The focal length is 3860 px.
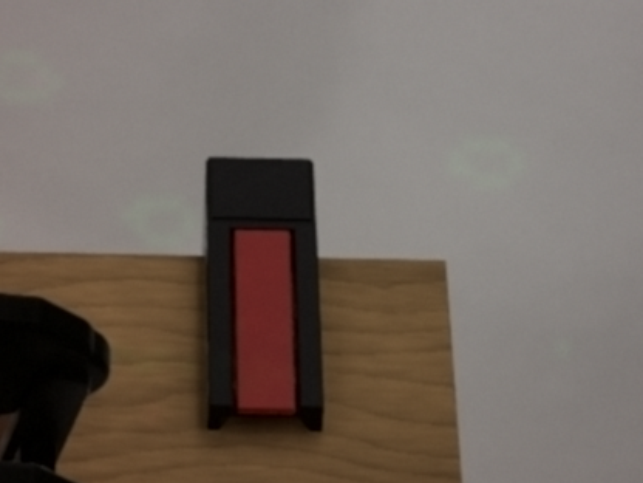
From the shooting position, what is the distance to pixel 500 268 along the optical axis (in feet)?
2.254

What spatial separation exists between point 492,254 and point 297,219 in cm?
13.6

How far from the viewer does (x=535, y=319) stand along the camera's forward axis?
0.678m

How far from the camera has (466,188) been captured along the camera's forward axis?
70.2 cm

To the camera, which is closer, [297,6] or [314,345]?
[314,345]

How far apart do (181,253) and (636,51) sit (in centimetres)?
10.4

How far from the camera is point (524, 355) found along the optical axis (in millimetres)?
672

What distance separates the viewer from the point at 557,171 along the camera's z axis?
0.707 meters

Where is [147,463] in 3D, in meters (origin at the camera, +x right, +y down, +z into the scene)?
(-0.024, 0.030, 0.528)

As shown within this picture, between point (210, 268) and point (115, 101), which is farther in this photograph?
point (115, 101)

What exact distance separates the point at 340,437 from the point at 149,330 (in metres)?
0.033

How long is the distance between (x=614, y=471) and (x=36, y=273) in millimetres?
138

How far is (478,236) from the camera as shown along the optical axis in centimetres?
69.3

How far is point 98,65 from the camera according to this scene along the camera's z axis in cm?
72.1

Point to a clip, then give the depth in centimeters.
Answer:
(252, 220), 55.7 centimeters

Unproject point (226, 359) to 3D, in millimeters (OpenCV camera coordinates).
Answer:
(-13, 16, 536)

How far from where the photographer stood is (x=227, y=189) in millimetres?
562
